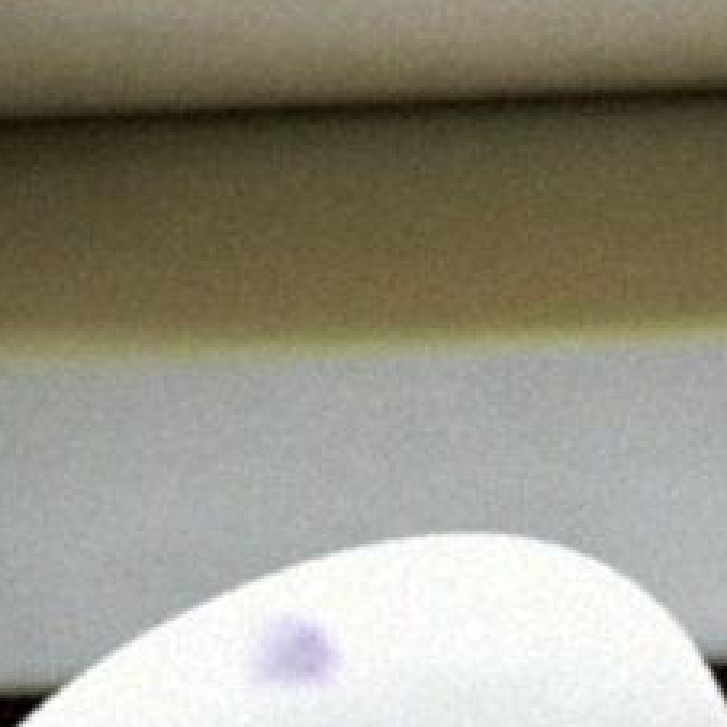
- Need depth of the surface at (587, 644) from the camera.
- About 11.2 centimeters.
- Need depth of the surface at (361, 686) from the camera.
- About 10.8 centimeters.
- Need depth of the surface at (542, 677) from the camera.
- About 11.0 centimeters.
